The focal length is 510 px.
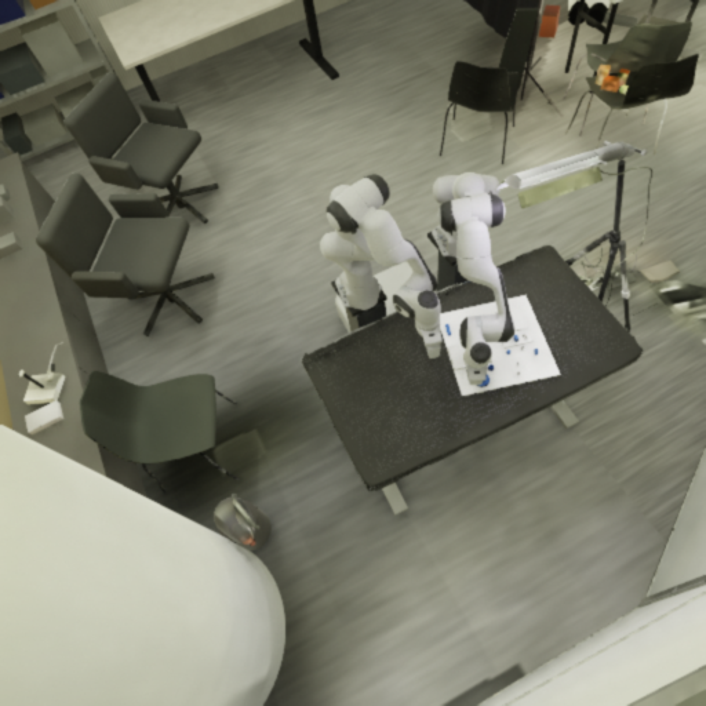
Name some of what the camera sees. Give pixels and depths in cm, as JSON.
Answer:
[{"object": "black chair", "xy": [472, 83], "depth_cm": 308.4}, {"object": "swivel chair", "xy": [148, 248], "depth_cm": 286.8}, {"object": "light stand", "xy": [543, 193], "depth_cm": 140.2}]

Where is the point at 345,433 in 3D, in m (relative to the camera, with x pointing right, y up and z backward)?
(-0.029, -0.306, -1.942)

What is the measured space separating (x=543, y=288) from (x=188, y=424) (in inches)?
67.63

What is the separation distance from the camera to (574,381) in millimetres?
1932

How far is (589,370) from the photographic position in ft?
6.384

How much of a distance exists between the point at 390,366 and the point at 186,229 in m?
1.627

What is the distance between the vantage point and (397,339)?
2.114 m

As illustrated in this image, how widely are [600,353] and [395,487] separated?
1145 mm

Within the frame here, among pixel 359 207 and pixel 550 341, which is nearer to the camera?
pixel 359 207

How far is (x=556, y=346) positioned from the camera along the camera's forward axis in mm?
2012

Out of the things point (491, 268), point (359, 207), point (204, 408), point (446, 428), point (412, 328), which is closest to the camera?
point (359, 207)

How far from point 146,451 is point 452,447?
56.34 inches

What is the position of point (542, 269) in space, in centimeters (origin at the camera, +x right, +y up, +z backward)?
(81.3, 35.8, -219.5)

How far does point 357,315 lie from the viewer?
2.200 metres

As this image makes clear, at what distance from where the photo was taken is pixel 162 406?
98.66 inches

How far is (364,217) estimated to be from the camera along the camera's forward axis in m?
1.573

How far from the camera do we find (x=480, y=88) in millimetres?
3090

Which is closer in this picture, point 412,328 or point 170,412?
point 412,328
